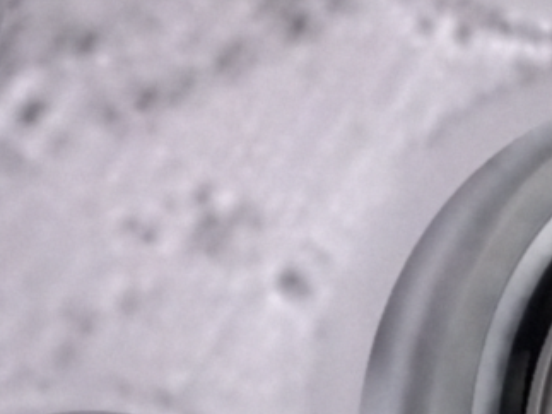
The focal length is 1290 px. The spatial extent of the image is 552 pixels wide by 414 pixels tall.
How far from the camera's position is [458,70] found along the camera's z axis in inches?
8.03

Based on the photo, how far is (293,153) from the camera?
0.191 metres

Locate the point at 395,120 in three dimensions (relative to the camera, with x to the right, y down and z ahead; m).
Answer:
(0.018, -0.013, 0.198)

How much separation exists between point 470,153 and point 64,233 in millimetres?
64

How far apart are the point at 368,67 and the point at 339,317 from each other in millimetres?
40

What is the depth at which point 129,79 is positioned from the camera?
0.616 feet

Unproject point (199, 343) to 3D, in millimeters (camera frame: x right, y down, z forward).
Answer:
(-11, 19, 178)

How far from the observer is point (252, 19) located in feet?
0.645

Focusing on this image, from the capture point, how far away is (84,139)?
7.20 inches

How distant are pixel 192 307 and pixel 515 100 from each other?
0.064 m

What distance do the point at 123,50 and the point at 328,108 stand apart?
0.032 metres

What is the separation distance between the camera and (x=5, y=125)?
18.0cm

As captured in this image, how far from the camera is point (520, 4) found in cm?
21.2

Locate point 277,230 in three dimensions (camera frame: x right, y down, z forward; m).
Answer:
(0.000, 0.003, 0.187)

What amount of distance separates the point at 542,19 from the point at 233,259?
2.73 inches

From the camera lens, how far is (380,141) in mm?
196

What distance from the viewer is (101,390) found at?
0.172 metres
